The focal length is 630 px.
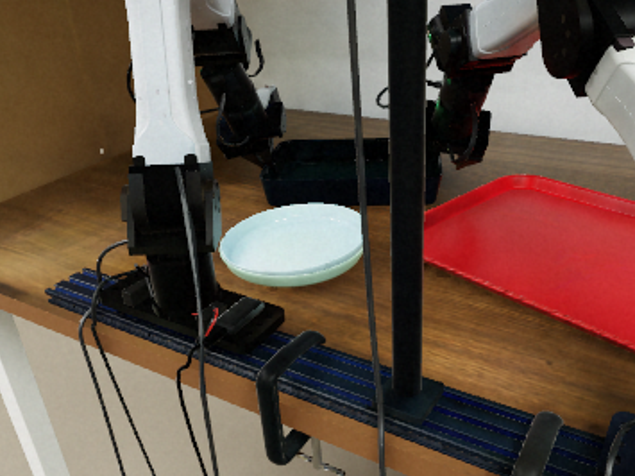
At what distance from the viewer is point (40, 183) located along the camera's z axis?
1.094 metres

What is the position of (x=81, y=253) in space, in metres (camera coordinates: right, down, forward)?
(-0.316, 0.021, 0.851)

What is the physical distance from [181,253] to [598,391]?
1.285ft

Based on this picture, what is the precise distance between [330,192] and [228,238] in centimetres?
18.1

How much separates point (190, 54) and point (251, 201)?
39.1 cm

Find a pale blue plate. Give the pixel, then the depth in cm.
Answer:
(313, 226), 84.6 cm

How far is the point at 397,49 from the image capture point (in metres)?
0.382

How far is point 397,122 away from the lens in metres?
0.403

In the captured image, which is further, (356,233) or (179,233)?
(356,233)

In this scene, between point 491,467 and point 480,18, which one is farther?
point 480,18

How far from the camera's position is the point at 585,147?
108.2 cm

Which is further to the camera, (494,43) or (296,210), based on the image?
(296,210)

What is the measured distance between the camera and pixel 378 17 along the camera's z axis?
123.3 cm

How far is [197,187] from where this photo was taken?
22.91 inches

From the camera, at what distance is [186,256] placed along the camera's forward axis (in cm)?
59.4

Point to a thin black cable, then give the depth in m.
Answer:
(367, 247), 0.451 m

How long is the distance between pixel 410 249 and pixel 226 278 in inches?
14.38

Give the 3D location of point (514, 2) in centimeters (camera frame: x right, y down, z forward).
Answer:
(18.6, -22.2, 60.9)

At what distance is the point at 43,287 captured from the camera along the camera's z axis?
77.3 centimetres
